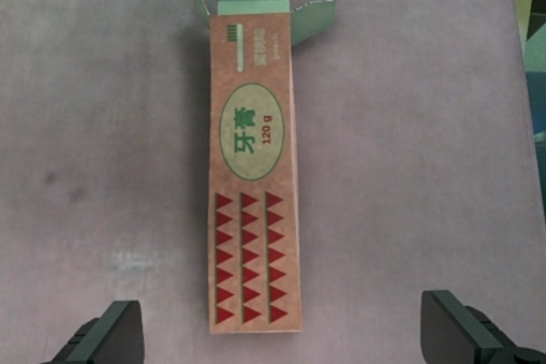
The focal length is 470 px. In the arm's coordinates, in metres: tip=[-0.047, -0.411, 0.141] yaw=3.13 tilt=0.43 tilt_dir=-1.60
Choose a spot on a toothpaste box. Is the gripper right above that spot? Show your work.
Toothpaste box: pixel (251, 126)
Going straight down, the gripper lands at: (279, 314)
Gap right in the image ≈ -0.010 m
Gap up in the image ≈ 0.097 m
Image right, in the arm's axes = (cos(yaw), sin(yaw)) = (cos(3.13), sin(3.13)) = (-1.000, 0.012)
Image up, in the arm's axes = (-sin(yaw), cos(yaw)) = (-0.012, -1.000)
Move = gap right × image right + gap up × image up = -0.010 × (-1.000, 0.012) + 0.097 × (-0.012, -1.000) = (0.009, -0.097) m
Goal = tip + move = (-0.047, -0.411) + (0.009, -0.097) = (-0.038, -0.508) m
Distance to move = √(0.009² + (-0.097)²) = 0.097 m
Lined up (within 0.02 m)? 0.097 ≥ 0.02, so no
